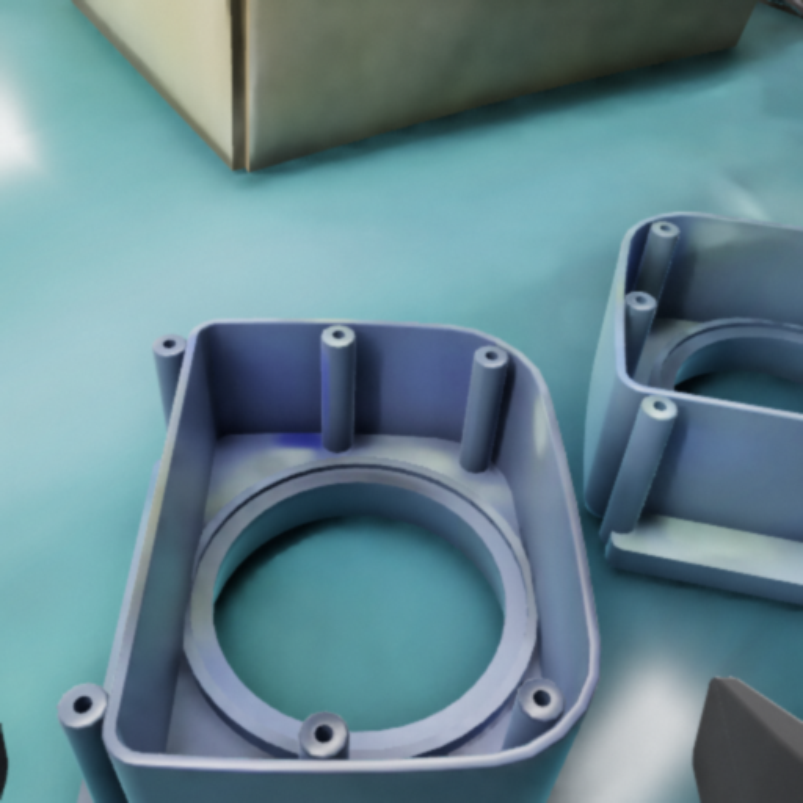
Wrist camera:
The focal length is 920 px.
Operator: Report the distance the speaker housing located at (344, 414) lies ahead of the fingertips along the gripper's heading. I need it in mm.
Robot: 64 mm
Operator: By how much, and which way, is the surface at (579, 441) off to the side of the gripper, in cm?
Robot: 4.4 cm right
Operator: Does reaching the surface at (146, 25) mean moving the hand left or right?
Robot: left
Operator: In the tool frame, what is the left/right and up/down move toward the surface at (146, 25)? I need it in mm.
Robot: 67 mm left, then 65 mm up
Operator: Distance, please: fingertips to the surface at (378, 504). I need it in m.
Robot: 0.061 m
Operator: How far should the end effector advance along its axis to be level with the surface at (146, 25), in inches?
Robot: 8.7 in
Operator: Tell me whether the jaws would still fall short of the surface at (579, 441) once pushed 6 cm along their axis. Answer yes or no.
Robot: yes
